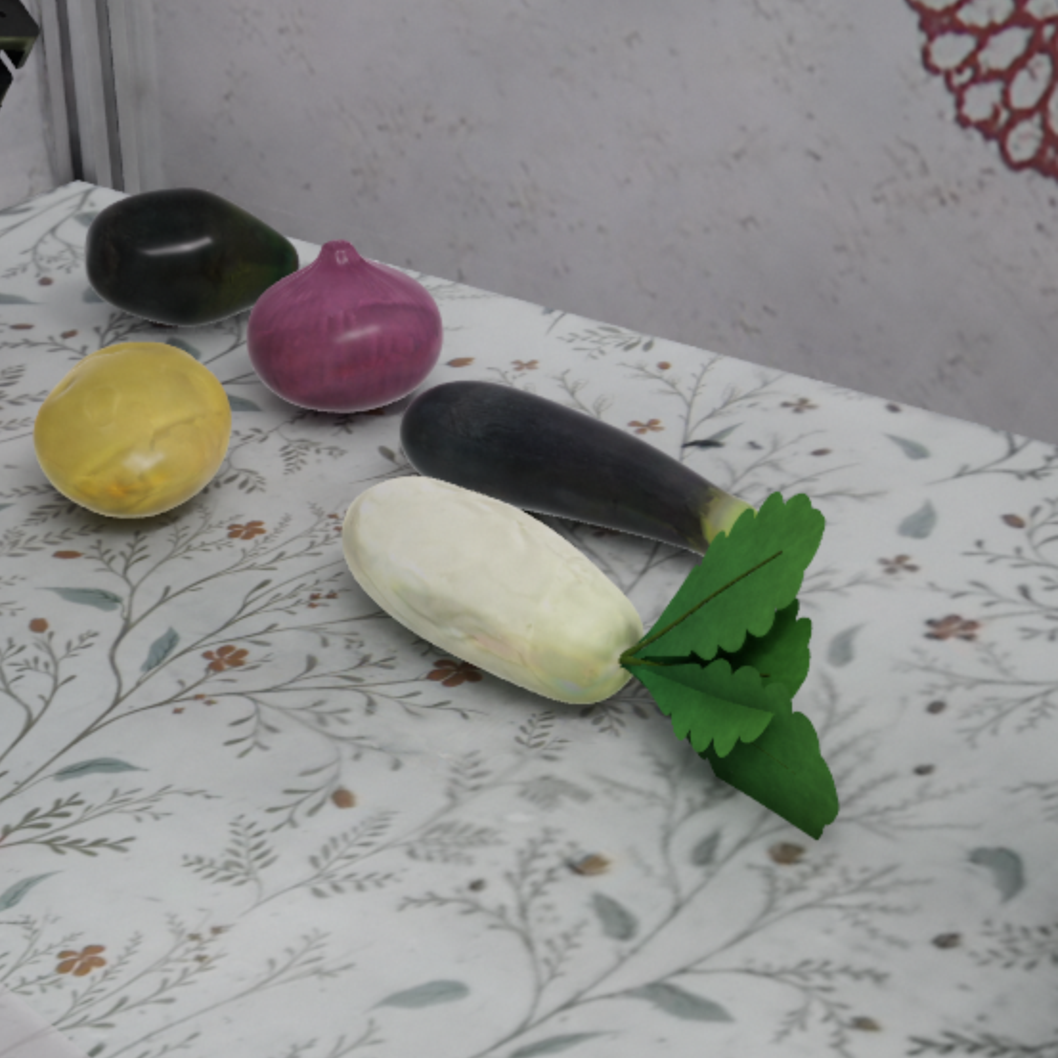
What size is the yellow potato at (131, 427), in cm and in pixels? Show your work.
Actual span ≈ 6.5 cm
Opposite edges: (72, 368), (197, 493)
Span in the image = √((197 − 72)² + (493 − 368)²) = 177 px
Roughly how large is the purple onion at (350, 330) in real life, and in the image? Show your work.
Actual span ≈ 7.1 cm
Opposite edges: (275, 391), (415, 279)
Span in the image = √((415 − 275)² + (391 − 279)²) = 179 px
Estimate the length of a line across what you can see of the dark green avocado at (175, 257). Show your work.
Actual span ≈ 9.0 cm
Opposite edges: (84, 257), (298, 257)
Span in the image = 298 − 84 = 214 px
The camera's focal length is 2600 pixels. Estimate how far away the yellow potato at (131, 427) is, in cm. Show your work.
Distance from the camera = focal length × actual span / span in the image = 2600 × 6.5 / 177 = 95.5 cm
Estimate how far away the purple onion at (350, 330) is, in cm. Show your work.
Distance from the camera = focal length × actual span / span in the image = 2600 × 7.1 / 179 = 103.1 cm
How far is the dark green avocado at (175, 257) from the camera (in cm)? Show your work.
Distance from the camera = focal length × actual span / span in the image = 2600 × 9.0 / 214 = 109.3 cm
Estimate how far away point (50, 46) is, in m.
1.292
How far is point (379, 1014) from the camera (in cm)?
67.7
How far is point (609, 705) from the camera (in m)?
0.815
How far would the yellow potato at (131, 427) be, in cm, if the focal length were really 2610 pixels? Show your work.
Distance from the camera = focal length × actual span / span in the image = 2610 × 6.5 / 177 = 95.8 cm
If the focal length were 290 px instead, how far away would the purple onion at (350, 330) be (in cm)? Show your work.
Distance from the camera = focal length × actual span / span in the image = 290 × 7.1 / 179 = 11.5 cm
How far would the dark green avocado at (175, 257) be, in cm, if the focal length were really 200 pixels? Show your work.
Distance from the camera = focal length × actual span / span in the image = 200 × 9.0 / 214 = 8.4 cm
